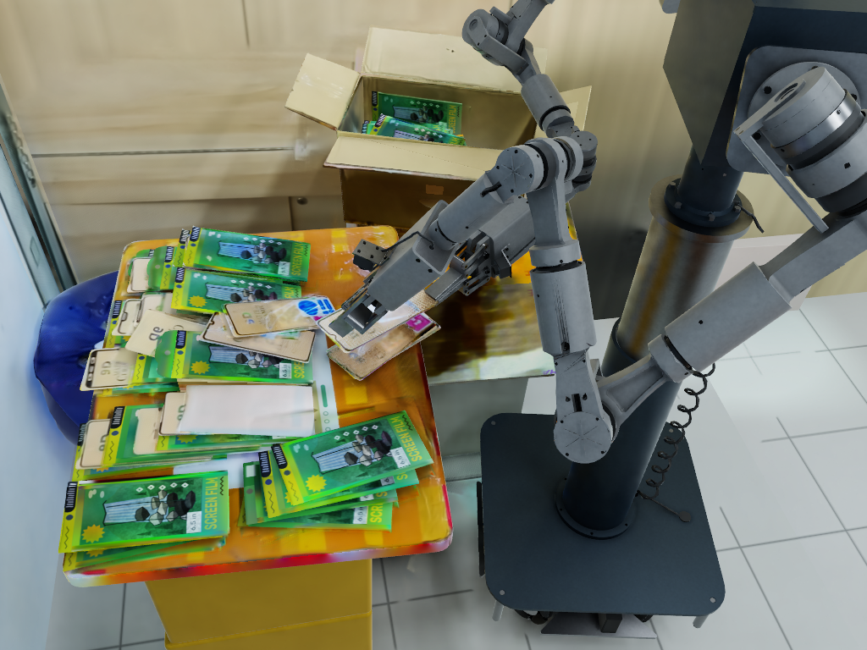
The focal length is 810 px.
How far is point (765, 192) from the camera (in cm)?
243.2
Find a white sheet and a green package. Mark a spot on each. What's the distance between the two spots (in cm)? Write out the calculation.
White sheet: pixel (245, 404), depth ≈ 108.3 cm
Green package: pixel (345, 458), depth ≈ 102.2 cm
Difference across the image ≈ 15.4 cm
Depth difference = 108.3 - 102.2 = 6.1 cm
Total distance = √(difference across the image² + depth difference²) = √(15.4² + 6.1²) = 16.6 cm
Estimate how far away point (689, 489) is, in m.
1.94
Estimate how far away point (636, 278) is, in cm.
139.1
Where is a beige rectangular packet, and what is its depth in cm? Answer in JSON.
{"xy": [268, 316], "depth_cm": 119.2}
